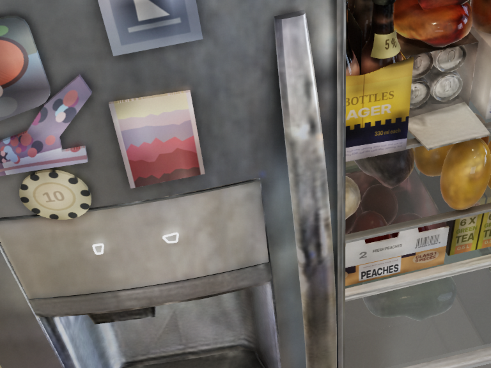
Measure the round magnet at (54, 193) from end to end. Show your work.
True size: about 6.1 cm
Opposite edges: (20, 185), (90, 203)
Size in pixels = sqrt((90 - 20)^2 + (203 - 185)^2) = 72 px
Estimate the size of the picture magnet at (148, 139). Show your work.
True size: about 6.5 cm
Opposite edges: (119, 145), (197, 131)
Size in pixels = sqrt((197 - 119)^2 + (145 - 131)^2) = 79 px
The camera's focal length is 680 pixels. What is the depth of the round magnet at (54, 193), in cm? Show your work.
Depth = focal length * true size / size in pixels = 680 * 6.1 / 72 = 57.6 cm
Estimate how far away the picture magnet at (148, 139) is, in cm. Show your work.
Depth = focal length * true size / size in pixels = 680 * 6.5 / 79 = 55.9 cm
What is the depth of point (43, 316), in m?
0.71
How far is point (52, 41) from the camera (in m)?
0.50
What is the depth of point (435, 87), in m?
0.98
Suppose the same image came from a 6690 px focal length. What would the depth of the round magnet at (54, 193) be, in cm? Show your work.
Depth = focal length * true size / size in pixels = 6690 * 6.1 / 72 = 566.8 cm
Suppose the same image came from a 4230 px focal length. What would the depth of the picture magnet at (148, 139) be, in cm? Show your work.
Depth = focal length * true size / size in pixels = 4230 * 6.5 / 79 = 348.0 cm
